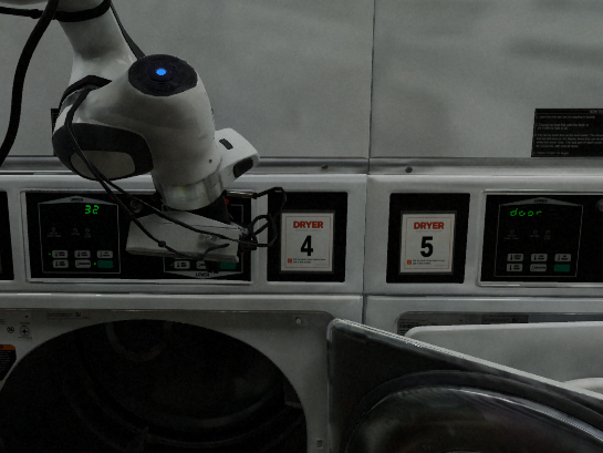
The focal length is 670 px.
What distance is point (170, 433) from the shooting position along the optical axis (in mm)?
1737

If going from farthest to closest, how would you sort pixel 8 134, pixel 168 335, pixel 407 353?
pixel 168 335
pixel 407 353
pixel 8 134

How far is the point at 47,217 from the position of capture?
97.2cm

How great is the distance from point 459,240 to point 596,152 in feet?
0.751

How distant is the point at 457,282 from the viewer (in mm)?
1020

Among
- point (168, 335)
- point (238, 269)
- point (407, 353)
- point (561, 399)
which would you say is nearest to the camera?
point (561, 399)

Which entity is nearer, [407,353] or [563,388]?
[563,388]

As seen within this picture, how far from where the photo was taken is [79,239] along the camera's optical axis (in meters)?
0.982

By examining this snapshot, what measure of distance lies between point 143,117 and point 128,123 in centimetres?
1.9

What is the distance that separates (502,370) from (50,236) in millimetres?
661

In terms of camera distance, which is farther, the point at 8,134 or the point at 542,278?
the point at 542,278

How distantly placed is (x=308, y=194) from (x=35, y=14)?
0.459 metres

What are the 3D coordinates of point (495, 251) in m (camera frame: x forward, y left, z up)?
(1.010, -0.286, -0.037)

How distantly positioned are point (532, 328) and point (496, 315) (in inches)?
2.72

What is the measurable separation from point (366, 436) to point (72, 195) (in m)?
0.558

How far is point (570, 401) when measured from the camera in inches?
31.78

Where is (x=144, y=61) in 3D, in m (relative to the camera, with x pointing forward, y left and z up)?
(0.684, 0.165, 0.173)

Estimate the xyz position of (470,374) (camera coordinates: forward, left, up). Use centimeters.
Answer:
(87.6, -21.6, -19.0)

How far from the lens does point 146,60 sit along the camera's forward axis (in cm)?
68.6

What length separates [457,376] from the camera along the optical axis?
0.887m

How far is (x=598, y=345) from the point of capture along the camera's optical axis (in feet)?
3.339

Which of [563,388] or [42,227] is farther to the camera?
[42,227]

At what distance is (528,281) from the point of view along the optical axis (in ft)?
3.357
